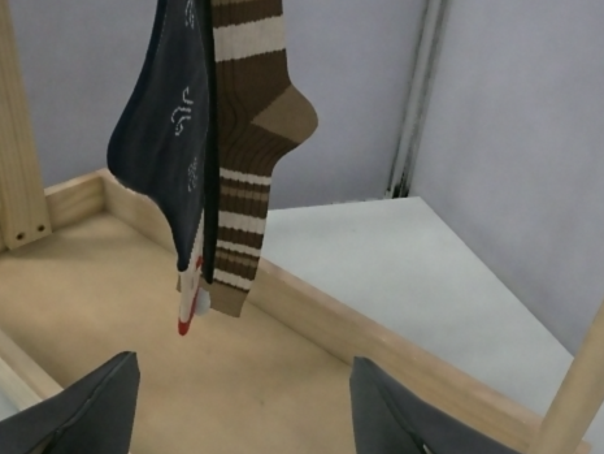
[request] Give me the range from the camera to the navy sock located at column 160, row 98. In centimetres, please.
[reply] It's 24.4 cm away.
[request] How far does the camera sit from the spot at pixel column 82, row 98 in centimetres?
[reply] Depth: 65.8 cm.
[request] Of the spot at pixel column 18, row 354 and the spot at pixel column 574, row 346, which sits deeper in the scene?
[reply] the spot at pixel column 574, row 346
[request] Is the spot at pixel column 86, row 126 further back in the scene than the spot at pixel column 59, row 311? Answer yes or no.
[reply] yes
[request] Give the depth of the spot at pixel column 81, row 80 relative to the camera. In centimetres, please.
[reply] Close to 64.7 cm.
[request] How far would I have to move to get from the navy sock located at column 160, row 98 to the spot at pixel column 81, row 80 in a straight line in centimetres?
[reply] roughly 45.9 cm
